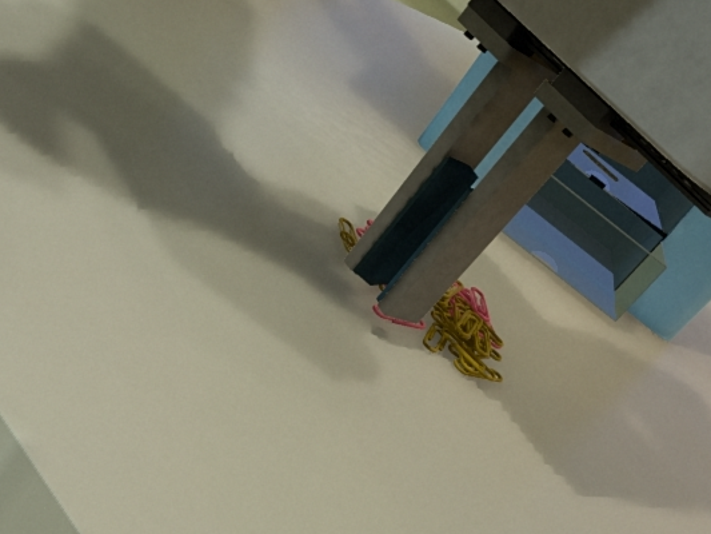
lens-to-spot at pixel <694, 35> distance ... 340 mm
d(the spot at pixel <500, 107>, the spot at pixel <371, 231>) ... 63 mm
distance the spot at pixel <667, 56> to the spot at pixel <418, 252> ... 108 mm
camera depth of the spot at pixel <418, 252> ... 407 mm
